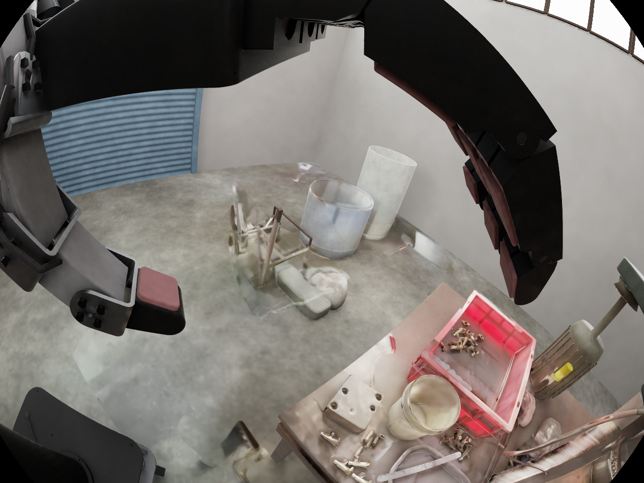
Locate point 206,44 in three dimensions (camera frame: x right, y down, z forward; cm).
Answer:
(-2.7, -4.6, 4.4)

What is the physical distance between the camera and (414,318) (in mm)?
759

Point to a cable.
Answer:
(508, 453)

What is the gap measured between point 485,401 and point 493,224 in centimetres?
66.0

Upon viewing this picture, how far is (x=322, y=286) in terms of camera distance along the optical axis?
1.75m

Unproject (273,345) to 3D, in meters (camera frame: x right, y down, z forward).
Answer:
(-0.285, 0.619, 1.433)

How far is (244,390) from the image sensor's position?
1.16m

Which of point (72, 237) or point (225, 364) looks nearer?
point (72, 237)

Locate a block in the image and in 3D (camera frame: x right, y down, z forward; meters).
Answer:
(358, 405), at (0.076, 0.339, 0.459)

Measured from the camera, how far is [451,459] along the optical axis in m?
0.35

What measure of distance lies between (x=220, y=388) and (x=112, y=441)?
68.1cm

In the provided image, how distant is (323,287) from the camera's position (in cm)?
174.7

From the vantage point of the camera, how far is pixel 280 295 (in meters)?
1.78

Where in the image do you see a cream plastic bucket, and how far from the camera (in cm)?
(406,420), 40.1 cm

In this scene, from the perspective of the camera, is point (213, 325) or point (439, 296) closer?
point (439, 296)

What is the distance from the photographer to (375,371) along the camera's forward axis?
1.898 ft

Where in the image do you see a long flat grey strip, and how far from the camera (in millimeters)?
(408, 471), 334 millimeters

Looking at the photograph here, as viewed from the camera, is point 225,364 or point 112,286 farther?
point 225,364

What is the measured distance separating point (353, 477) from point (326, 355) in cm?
114.0

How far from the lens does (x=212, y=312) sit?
1502 mm

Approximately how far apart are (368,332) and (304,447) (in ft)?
4.42
